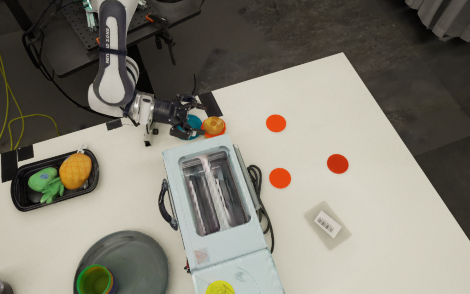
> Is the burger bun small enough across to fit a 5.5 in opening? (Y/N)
Y
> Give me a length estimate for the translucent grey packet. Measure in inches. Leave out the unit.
4.7
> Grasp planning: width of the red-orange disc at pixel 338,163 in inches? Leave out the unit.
2.7
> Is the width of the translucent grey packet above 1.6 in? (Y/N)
Y
